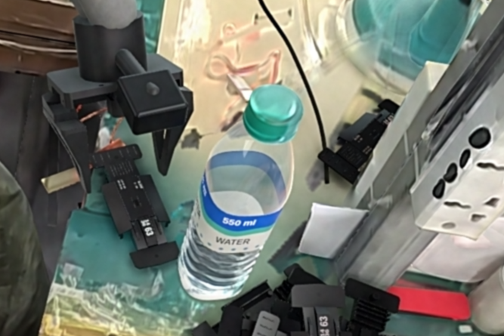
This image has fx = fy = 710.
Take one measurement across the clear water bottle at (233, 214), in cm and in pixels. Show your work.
True size ≈ 6.0 cm
Opposite edges: (195, 199), (271, 230)
Apparent size = √((271 − 195)² + (230 − 199)²) = 82 px
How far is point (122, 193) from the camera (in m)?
0.639
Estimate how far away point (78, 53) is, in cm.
56.9
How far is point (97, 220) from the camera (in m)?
0.639
